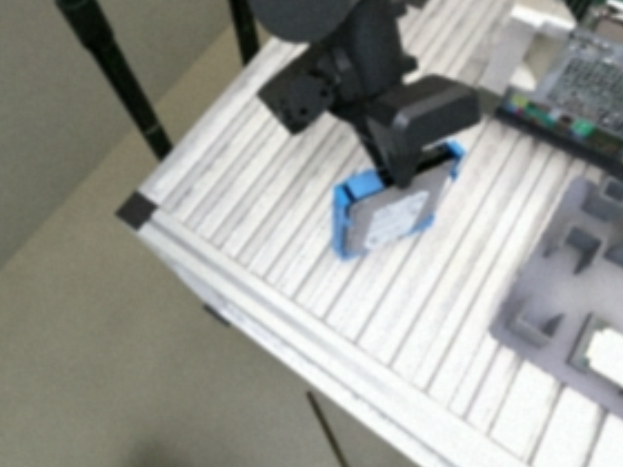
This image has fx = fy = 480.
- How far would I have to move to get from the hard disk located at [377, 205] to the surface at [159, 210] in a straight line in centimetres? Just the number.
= 29.4
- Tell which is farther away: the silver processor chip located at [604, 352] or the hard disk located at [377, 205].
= silver processor chip
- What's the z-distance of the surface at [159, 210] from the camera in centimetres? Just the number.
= 57.7
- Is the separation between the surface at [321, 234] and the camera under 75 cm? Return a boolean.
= True
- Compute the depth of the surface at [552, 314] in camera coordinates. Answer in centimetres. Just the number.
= 52.7
